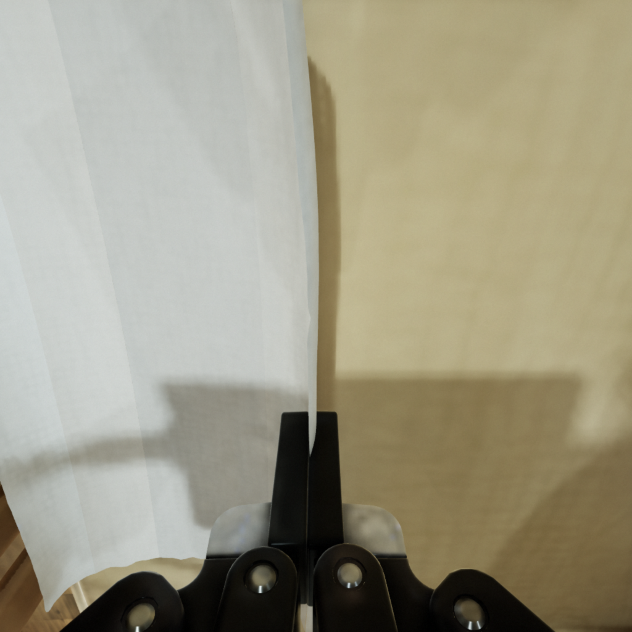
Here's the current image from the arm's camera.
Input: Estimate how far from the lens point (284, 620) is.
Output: 7cm.
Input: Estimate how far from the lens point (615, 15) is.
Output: 11cm.
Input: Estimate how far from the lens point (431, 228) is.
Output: 13cm.
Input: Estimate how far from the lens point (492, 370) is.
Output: 16cm.
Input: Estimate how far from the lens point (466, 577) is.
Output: 7cm.
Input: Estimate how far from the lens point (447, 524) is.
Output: 20cm.
